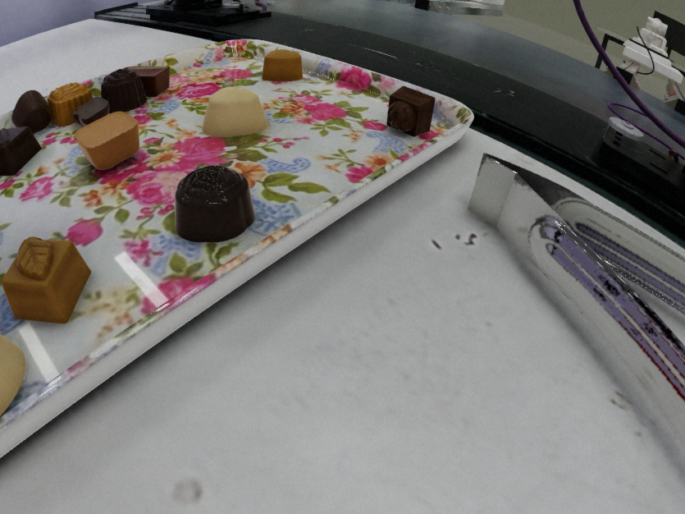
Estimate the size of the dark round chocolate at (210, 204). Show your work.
Real size ≈ 2.6 cm
Opposite edges: (174, 204), (252, 204)
Size in pixels = 252 - 174 = 78 px
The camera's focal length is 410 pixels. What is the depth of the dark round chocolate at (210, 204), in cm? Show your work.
Depth = focal length × real size / size in pixels = 410 × 2.6 / 78 = 13.7 cm
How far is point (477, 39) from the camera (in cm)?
51.2
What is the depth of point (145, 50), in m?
0.343
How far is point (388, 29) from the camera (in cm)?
46.7
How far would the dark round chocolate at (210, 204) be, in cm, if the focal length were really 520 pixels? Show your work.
Depth = focal length × real size / size in pixels = 520 × 2.6 / 78 = 17.3 cm
